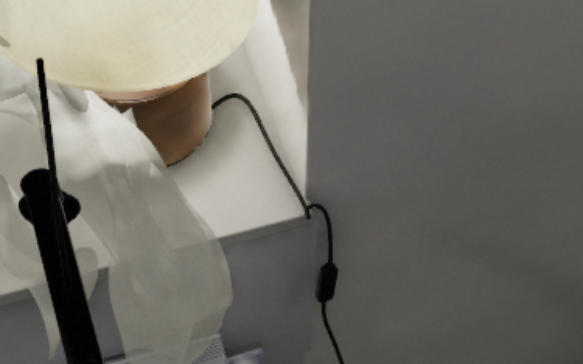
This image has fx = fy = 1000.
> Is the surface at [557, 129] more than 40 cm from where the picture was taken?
yes
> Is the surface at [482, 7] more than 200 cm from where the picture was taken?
no
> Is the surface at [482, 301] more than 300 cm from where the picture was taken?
no
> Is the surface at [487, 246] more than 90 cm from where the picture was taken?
yes
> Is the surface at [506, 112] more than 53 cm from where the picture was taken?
yes
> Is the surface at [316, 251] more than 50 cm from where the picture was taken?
yes
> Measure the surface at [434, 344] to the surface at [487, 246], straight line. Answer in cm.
~24.0 cm
